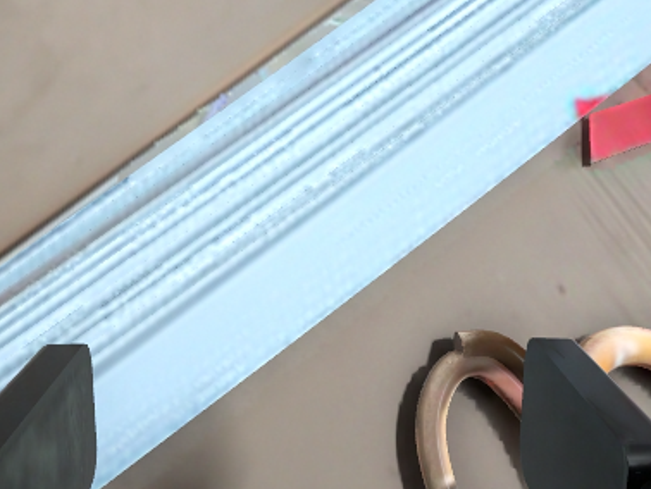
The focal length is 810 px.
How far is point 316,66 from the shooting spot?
0.205 m

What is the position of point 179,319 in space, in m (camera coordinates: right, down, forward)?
(-0.033, 0.017, 0.181)

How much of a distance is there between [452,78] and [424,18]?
0.062 ft

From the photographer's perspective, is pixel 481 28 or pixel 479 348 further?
pixel 481 28

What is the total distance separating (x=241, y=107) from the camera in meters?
0.200

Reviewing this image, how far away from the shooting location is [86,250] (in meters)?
0.185

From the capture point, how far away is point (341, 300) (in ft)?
0.615

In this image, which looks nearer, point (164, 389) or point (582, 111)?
point (164, 389)

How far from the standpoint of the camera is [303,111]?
200mm

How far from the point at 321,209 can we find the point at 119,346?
56mm

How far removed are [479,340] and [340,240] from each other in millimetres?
39

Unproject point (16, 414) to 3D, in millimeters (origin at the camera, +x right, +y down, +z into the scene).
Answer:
(-35, 19, 91)

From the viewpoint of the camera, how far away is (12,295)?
181 millimetres

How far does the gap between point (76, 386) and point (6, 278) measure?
0.082 m

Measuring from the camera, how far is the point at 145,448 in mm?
173

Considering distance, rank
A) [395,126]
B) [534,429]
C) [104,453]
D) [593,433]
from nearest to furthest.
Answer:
[593,433] < [534,429] < [104,453] < [395,126]

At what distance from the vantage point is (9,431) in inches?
3.42
